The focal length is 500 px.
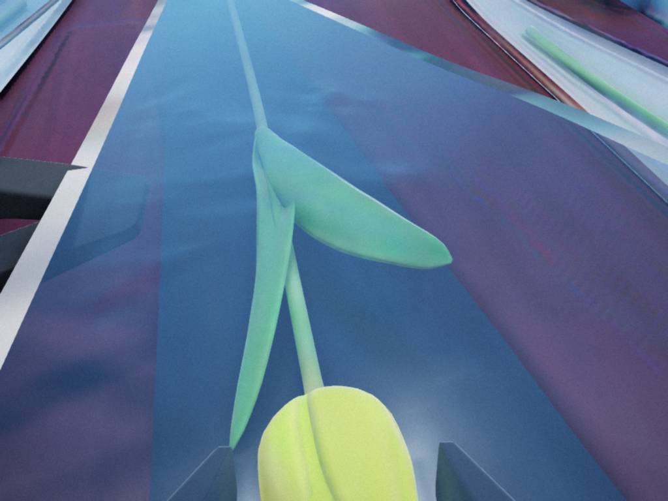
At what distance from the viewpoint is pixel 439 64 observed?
0.131m

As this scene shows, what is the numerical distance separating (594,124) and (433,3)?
271mm

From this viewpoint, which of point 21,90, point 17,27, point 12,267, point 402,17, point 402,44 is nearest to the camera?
point 12,267

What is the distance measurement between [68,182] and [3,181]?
0.049ft

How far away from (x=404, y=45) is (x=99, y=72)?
185 mm

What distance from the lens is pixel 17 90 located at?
0.818 ft

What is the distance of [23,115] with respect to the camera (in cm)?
23.4

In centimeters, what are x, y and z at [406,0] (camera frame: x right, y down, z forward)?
(4.7, -16.3, 32.8)

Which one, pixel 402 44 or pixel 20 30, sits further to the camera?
pixel 20 30

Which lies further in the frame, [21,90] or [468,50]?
[468,50]

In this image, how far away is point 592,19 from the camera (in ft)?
1.008

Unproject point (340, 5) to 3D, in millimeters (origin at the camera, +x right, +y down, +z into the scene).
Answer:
(4, -157, 322)

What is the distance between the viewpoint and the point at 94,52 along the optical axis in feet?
0.910

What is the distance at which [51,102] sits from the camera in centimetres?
24.1

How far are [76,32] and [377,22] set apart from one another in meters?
0.177

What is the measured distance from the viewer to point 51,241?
0.078m

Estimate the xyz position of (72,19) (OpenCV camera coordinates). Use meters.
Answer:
(-0.159, -0.141, 0.307)

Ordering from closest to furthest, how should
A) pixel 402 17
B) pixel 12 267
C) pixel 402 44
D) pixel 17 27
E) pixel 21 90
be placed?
1. pixel 12 267
2. pixel 402 44
3. pixel 21 90
4. pixel 17 27
5. pixel 402 17

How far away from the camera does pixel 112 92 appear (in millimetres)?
138

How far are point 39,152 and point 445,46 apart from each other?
21.3cm

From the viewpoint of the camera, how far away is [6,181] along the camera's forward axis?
0.320ft

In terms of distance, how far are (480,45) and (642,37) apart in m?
0.096

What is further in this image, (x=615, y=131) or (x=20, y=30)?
(x=20, y=30)
